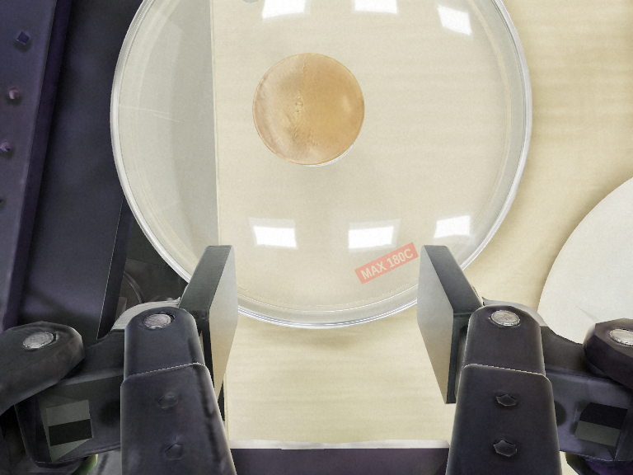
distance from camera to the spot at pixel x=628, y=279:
168 millimetres
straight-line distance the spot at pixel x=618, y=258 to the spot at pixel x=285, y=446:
149 millimetres
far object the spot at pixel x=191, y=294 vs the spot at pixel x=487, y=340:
The spot at pixel x=191, y=294
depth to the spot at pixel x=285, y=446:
72 millimetres
